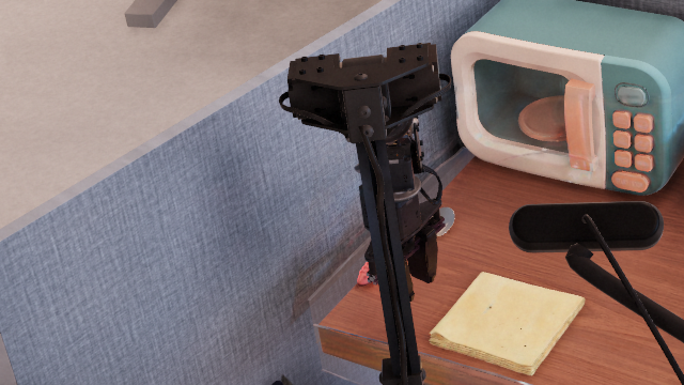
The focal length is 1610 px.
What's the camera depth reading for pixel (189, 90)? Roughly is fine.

3.3 meters.

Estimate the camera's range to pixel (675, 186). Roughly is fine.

1.6 meters.

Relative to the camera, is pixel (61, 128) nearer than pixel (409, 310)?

No.

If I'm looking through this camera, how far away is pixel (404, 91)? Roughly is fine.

1.1 meters.

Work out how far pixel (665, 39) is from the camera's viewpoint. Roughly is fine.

1.5 meters.

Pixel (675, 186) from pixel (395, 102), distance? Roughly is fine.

0.6 meters.

